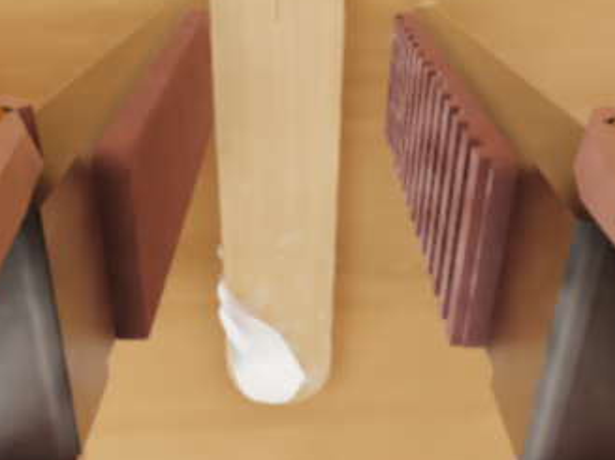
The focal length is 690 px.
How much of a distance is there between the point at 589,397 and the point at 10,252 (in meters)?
0.04

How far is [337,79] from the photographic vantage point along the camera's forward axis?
13.6 cm

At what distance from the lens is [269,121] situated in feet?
0.46

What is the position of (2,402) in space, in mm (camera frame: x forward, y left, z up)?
(50, 22, -13)

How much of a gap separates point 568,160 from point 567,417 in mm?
19

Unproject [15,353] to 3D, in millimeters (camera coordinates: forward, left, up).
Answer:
(48, 21, -9)

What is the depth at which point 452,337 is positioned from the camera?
65 mm

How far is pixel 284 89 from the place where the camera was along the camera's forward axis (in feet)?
0.45

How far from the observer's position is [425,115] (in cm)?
7.9

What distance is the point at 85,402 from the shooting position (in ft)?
0.18

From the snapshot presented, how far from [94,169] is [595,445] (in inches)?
1.73

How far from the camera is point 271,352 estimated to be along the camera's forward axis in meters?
0.17

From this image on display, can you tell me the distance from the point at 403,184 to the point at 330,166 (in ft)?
0.18

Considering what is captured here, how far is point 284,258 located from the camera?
0.16 meters

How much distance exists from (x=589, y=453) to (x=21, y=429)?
4.3 centimetres

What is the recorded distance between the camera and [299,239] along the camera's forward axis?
15.5cm

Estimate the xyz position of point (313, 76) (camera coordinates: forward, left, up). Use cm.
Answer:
(13.6, -0.1, 3.1)

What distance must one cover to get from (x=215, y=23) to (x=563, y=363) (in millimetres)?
102
